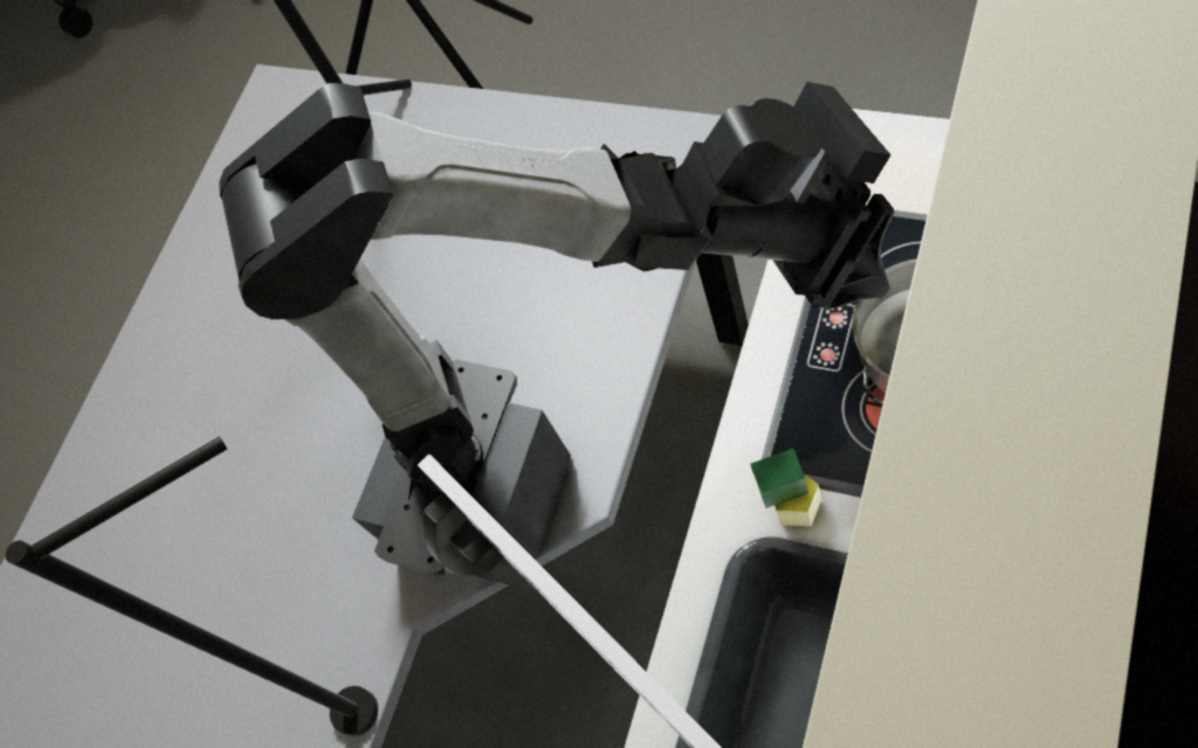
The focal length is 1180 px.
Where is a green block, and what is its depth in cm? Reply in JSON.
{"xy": [787, 484], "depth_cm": 90.7}
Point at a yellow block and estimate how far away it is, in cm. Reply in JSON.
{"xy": [806, 505], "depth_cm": 93.6}
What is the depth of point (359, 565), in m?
1.172
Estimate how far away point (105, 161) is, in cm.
212.2
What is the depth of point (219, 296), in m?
1.363
